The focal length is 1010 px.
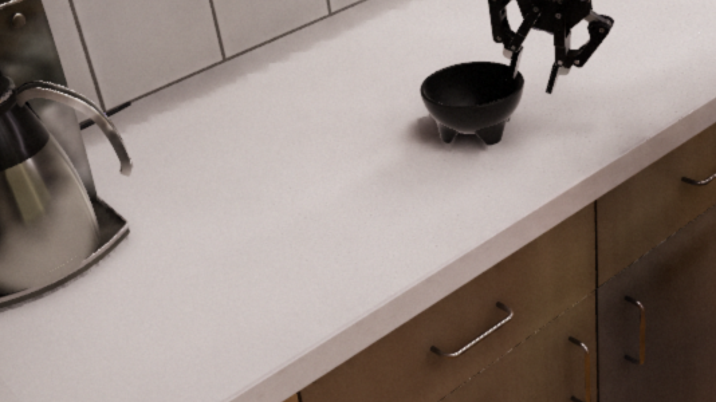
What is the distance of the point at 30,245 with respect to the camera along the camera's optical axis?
1020mm

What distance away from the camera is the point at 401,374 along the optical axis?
3.498 feet

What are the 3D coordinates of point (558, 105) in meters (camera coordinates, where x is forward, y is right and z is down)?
(1.251, 0.247, -0.118)

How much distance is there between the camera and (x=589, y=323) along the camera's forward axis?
1273 mm

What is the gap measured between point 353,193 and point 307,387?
0.253 metres

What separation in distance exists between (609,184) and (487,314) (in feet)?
0.655

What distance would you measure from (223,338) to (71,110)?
13.06 inches

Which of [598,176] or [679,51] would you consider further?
[679,51]

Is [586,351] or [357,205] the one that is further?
[586,351]

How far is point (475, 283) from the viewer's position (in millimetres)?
1093

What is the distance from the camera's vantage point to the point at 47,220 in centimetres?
102.3

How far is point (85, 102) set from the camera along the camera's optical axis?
40.67 inches

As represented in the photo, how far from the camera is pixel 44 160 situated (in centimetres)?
102.1

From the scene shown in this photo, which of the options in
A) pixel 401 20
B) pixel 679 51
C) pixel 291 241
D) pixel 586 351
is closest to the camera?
pixel 291 241

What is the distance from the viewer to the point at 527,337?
1.193 m

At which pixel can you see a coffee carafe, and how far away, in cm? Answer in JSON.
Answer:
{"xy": [15, 225], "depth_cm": 100.7}

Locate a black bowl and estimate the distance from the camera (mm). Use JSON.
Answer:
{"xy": [460, 107], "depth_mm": 1147}

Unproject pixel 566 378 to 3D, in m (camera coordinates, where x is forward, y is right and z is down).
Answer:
(1.283, 0.263, 0.225)

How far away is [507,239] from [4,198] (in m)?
0.510
